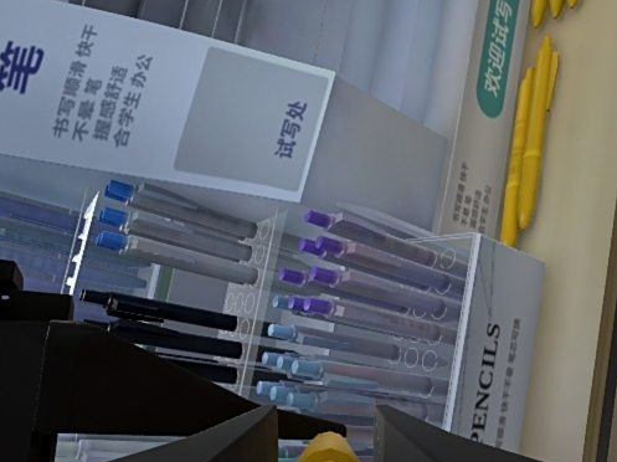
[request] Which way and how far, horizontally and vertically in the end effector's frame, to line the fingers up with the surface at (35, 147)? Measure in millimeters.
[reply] Left 161 millimeters, up 64 millimeters
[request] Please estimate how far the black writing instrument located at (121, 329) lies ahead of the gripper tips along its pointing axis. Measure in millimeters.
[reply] 149 millimeters
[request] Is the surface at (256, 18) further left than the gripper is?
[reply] Yep
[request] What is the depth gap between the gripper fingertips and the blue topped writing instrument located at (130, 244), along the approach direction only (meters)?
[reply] 0.16 meters
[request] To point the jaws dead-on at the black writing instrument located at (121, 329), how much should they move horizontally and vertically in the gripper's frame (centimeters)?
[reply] Left 11 centimeters, down 3 centimeters
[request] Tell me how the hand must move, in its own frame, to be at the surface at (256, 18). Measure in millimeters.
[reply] Left 49 millimeters, up 154 millimeters, forward 279 millimeters
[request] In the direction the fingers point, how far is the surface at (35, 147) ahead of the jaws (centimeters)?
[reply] 19 centimeters
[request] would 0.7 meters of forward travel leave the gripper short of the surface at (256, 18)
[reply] Nope
